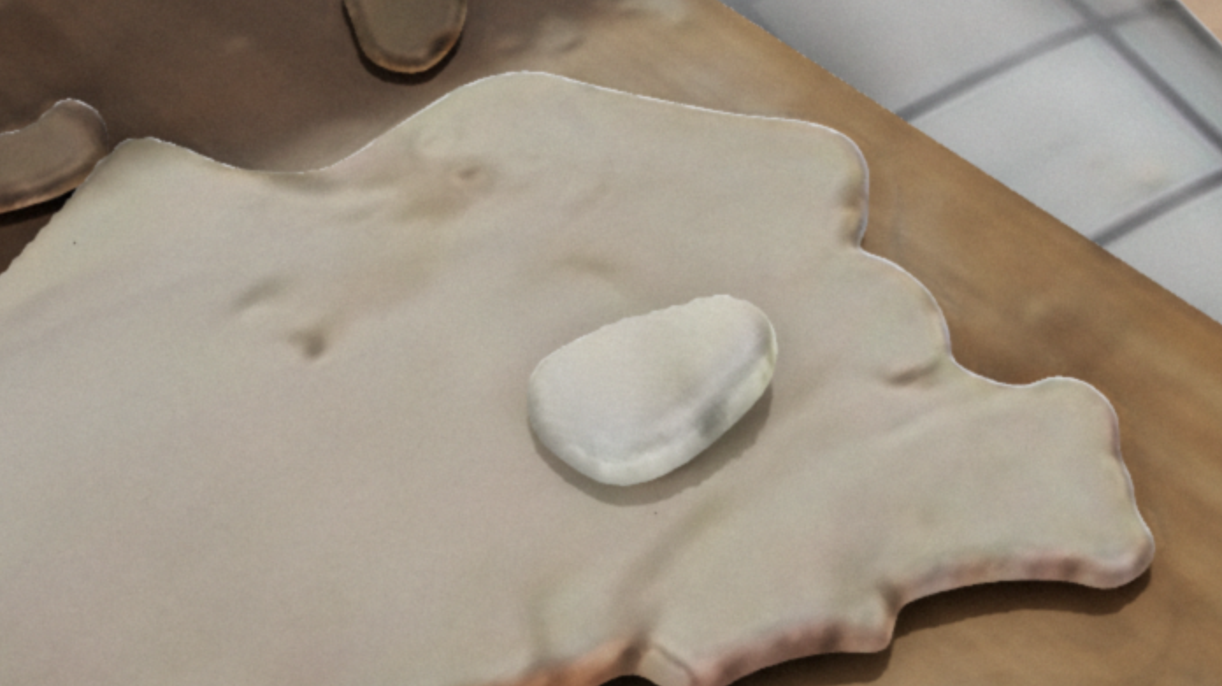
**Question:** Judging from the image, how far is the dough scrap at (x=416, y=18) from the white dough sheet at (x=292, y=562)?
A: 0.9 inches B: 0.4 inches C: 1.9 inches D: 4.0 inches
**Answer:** D

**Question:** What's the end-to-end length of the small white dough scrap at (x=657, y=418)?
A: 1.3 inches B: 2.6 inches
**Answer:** A

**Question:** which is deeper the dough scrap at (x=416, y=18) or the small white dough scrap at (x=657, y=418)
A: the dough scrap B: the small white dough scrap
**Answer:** A

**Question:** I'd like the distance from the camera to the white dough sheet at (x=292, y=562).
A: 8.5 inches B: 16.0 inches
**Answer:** A

